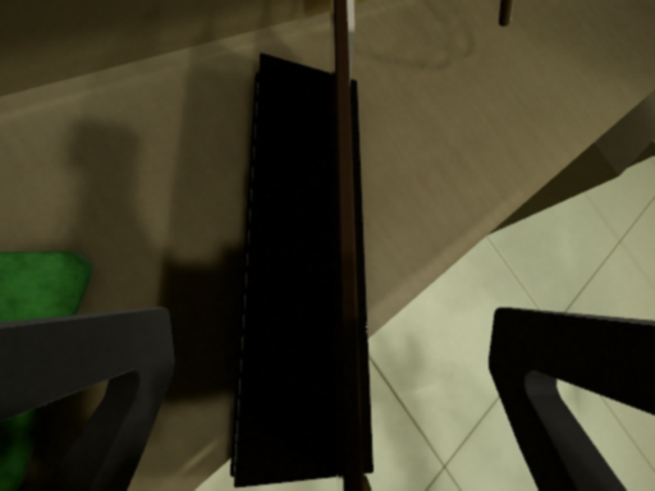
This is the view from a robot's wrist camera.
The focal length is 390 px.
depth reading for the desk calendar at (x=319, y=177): 246 mm
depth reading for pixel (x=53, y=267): 183 mm
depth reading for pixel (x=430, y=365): 1052 mm
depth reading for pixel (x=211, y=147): 249 mm
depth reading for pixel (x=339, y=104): 129 mm
